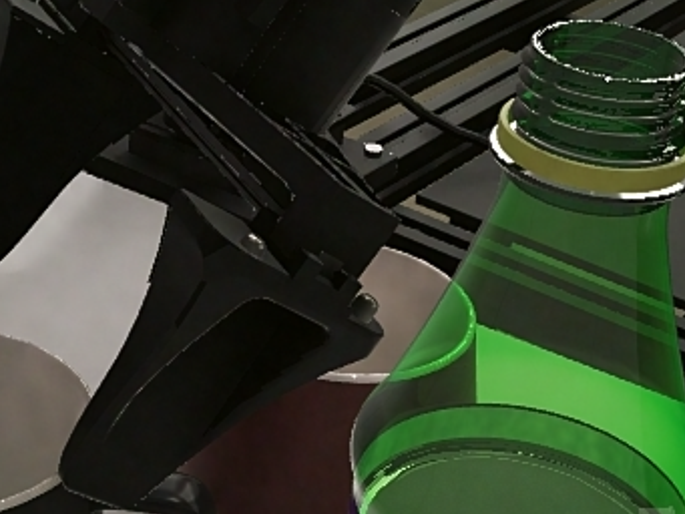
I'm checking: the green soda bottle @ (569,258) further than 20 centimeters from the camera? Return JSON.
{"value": true}
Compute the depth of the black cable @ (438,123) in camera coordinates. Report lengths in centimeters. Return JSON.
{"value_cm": 89.8}
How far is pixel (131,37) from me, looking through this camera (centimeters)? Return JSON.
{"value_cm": 37.0}
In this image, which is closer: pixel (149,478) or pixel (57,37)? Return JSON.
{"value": "pixel (149,478)"}
